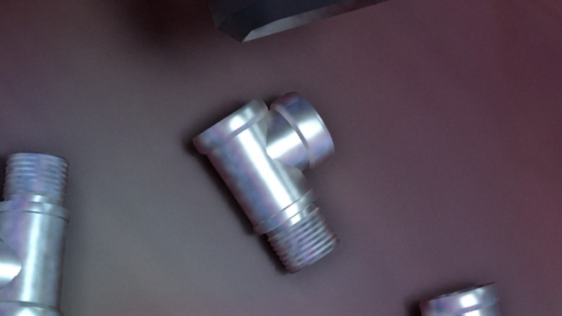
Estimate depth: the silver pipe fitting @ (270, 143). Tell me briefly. 572 mm.
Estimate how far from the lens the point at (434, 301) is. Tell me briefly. Looks like 578 mm.
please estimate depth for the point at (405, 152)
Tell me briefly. Looks like 606 mm.
